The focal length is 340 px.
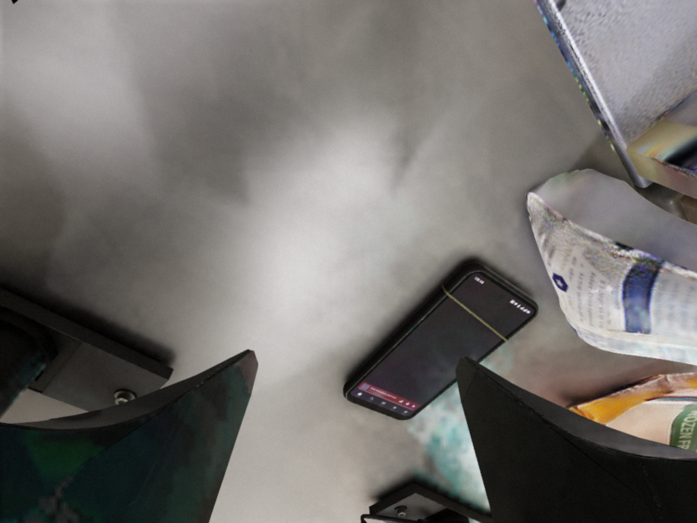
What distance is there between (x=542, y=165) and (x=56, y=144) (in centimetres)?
28.1

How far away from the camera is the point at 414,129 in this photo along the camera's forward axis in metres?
0.195

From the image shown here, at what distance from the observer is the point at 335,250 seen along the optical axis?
233mm

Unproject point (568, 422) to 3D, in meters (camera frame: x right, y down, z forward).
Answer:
(0.051, 0.038, 0.079)

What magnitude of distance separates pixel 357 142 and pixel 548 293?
195mm

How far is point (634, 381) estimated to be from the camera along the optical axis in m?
0.341

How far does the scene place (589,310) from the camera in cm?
21.3

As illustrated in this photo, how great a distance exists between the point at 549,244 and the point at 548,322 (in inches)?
4.16

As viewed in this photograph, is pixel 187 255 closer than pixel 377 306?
Yes

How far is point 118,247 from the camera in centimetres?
21.9

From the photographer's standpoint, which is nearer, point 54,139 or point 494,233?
point 54,139

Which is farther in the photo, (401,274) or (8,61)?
(401,274)

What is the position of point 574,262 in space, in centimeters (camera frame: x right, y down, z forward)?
(13.4, 0.1, 20.1)

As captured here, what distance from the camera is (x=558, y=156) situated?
210 mm

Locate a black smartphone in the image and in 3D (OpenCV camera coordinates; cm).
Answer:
[484, 317], at (10.5, 4.4, 26.3)

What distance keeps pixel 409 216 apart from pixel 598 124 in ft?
0.400

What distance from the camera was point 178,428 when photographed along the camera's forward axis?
90 millimetres

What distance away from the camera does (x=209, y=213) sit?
8.34 inches
